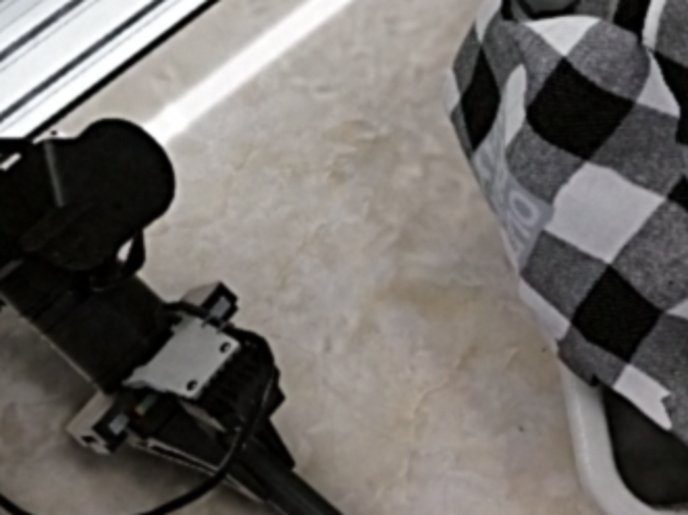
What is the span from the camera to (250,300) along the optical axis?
118.8 centimetres

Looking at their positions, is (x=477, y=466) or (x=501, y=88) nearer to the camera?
(x=501, y=88)

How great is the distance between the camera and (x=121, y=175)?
40.76 inches

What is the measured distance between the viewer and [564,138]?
38.82 inches

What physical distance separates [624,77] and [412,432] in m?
0.286

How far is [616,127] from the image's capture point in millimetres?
977

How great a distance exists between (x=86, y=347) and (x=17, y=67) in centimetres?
20.8

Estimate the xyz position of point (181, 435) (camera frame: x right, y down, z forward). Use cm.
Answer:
(-8.2, 9.0, 109.5)

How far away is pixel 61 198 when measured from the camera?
3.314ft

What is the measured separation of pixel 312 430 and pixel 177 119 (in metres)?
0.196

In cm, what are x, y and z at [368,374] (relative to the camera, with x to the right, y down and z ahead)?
(1.4, 6.4, 117.9)

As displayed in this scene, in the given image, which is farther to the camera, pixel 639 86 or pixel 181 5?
pixel 181 5

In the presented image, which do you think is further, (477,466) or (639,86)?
(477,466)

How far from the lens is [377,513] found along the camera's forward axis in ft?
3.789

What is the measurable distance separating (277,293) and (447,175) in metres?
0.120

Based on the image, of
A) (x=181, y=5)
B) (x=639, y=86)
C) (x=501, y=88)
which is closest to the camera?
(x=639, y=86)

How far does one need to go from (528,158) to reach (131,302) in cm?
22.9

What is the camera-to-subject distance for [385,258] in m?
1.201

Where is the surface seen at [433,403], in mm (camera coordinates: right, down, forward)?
(49, 79, 1176)

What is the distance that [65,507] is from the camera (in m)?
1.144

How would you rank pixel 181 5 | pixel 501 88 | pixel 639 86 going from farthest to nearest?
pixel 181 5, pixel 501 88, pixel 639 86

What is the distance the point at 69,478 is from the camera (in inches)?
45.24

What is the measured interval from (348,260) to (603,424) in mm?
197
